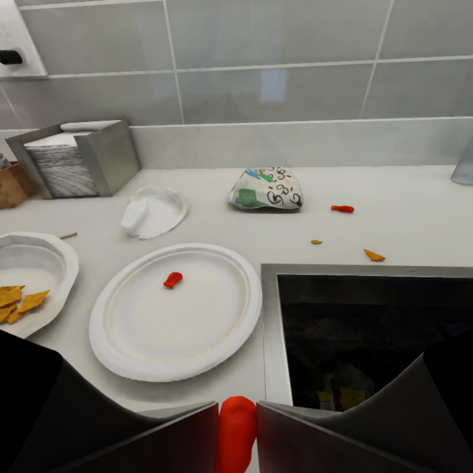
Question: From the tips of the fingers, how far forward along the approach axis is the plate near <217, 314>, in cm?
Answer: 11.4 cm ahead.

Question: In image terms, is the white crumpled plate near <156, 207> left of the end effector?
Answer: Yes

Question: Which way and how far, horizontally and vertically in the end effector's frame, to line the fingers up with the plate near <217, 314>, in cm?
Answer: Shift 1.7 cm to the left and 1.8 cm down.

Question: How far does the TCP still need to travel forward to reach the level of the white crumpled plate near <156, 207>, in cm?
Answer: Still 30.1 cm.

